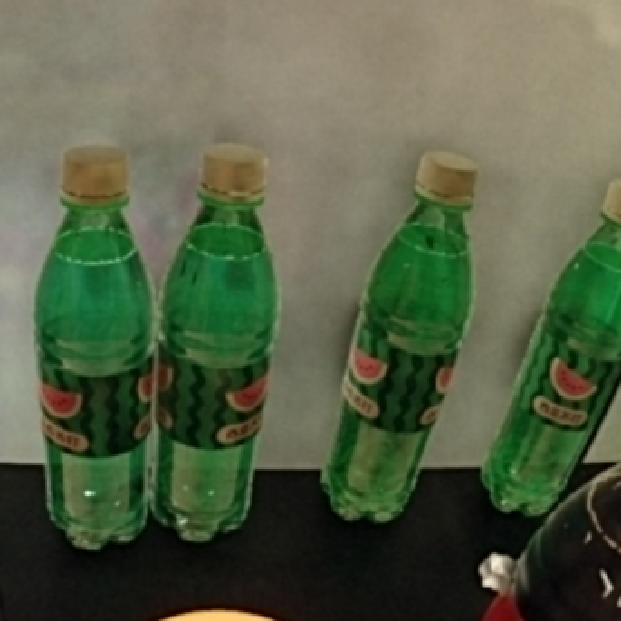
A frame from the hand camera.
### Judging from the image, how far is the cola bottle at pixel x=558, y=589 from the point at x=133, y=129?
28.5 cm

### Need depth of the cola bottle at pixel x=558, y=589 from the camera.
Roughly 20.6 cm.

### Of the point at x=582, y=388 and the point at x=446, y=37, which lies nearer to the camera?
The point at x=446, y=37 sits closer.

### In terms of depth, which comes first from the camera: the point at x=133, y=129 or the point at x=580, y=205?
The point at x=133, y=129 is closer.

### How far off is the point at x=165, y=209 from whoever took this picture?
Depth: 36.8 cm.

